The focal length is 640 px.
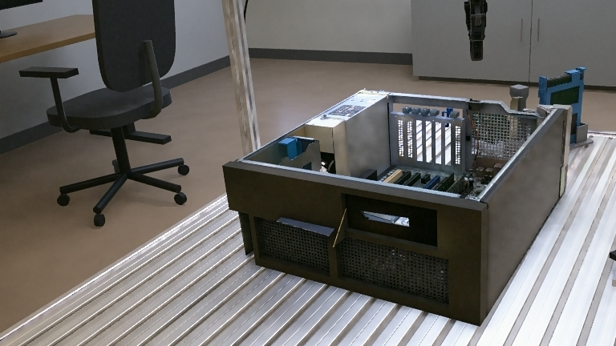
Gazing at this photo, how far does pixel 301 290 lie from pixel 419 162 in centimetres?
45.9

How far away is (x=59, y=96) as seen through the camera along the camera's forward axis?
2591 millimetres

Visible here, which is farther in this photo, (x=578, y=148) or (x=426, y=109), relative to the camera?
(x=578, y=148)

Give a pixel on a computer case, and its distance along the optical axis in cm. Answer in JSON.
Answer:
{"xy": [310, 230], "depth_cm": 91.9}

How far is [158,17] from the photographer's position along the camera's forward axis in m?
2.723

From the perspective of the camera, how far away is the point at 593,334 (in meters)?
0.808

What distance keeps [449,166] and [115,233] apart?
6.006ft

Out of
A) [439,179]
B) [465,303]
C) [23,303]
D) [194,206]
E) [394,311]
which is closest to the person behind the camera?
[465,303]

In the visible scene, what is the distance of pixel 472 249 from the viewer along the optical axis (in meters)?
0.801

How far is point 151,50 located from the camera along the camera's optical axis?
2658 mm

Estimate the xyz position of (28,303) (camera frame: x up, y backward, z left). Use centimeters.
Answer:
(-46.3, -224.7, 98.7)

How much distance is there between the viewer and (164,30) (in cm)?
278.2

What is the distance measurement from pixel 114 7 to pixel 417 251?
6.573 feet

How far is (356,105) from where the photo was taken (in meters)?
1.245

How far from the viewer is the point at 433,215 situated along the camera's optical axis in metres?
0.827

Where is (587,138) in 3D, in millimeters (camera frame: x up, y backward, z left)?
(77, -1413, -621)

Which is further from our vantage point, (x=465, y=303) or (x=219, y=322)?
(x=219, y=322)

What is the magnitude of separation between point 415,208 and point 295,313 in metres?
0.233
